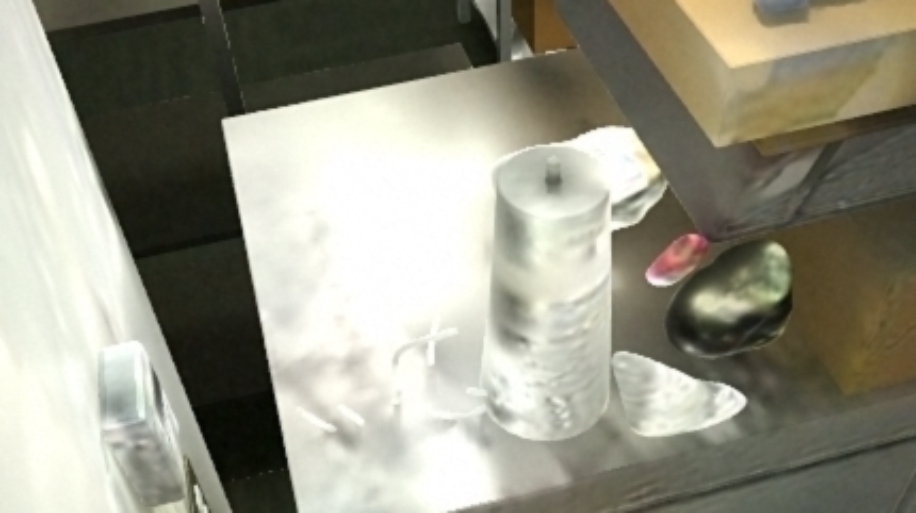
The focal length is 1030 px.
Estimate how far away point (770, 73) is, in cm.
48.9
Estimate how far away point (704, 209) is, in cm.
61.0
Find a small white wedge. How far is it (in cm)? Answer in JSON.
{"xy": [667, 392], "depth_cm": 62.1}
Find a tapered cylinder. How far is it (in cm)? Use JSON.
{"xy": [559, 305], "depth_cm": 59.2}
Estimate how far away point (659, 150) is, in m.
0.66
